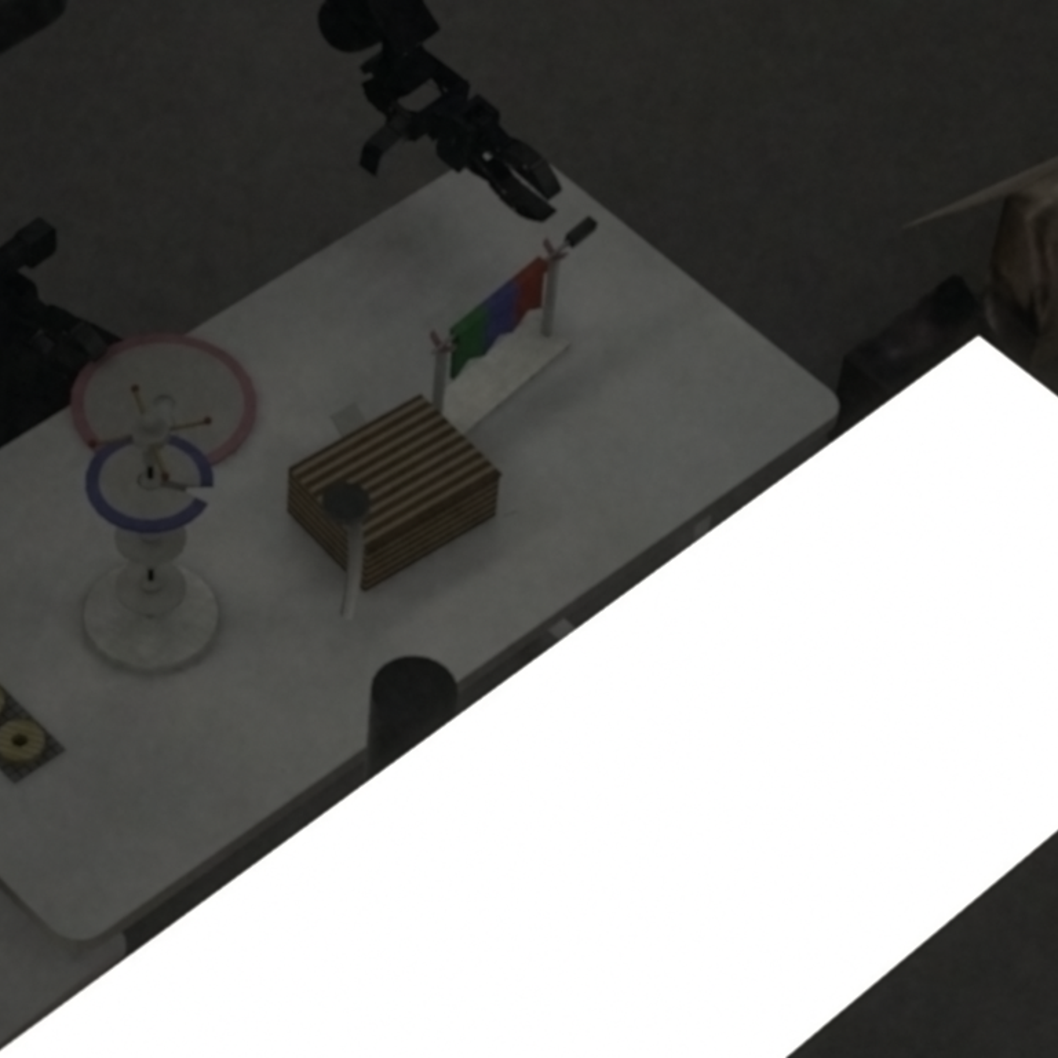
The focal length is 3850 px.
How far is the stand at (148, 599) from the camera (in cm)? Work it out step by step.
Real size ≈ 14.9 cm
Opposite edges: (85, 599), (216, 599)
Size in the image = 216 - 85 = 131 px
Distance from the camera = focal length × real size / size in the image = 3850 × 14.9 / 131 = 437.9 cm
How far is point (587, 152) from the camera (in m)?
5.984
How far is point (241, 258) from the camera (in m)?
5.786
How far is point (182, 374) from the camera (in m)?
4.632
